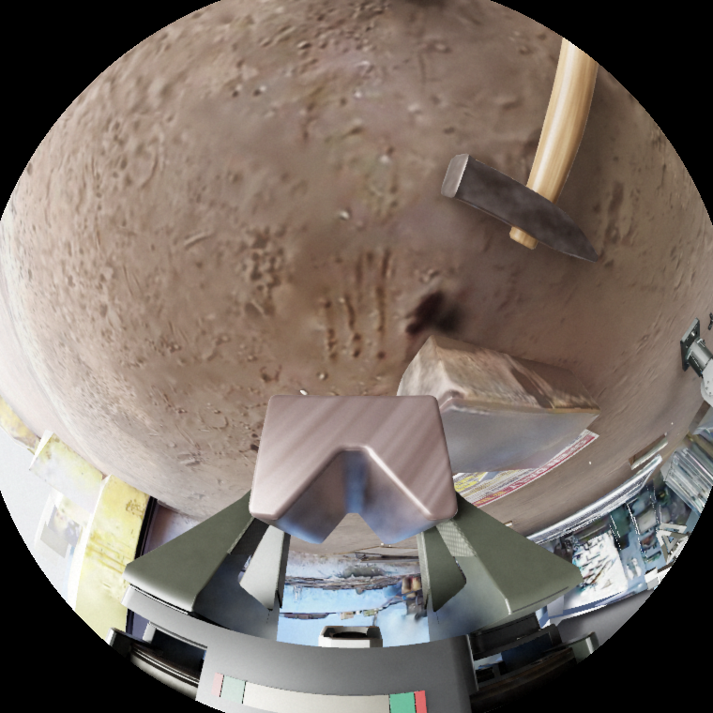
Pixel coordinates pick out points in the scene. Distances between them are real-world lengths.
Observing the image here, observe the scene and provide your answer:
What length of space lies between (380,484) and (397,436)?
0.016m

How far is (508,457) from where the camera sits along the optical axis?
24.8 cm

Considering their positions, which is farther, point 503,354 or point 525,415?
point 503,354

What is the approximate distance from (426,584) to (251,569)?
6.5 cm

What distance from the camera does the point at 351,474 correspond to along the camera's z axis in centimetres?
8.1

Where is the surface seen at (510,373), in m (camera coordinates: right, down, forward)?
(0.152, 0.017, 0.227)

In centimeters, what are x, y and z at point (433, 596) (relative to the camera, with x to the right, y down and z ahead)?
(2.8, 8.6, 6.3)

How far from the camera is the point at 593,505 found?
2.395 feet

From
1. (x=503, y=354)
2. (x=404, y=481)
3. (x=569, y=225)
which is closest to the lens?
(x=404, y=481)

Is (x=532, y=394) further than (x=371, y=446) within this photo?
Yes

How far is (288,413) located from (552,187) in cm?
21.7

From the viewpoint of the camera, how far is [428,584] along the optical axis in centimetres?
6.7

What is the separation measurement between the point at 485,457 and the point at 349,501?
196 millimetres

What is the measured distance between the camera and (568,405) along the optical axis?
7.87 inches

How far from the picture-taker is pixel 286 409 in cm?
7.4

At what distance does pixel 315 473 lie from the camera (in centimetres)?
6.1

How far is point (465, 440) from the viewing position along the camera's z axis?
21.6cm
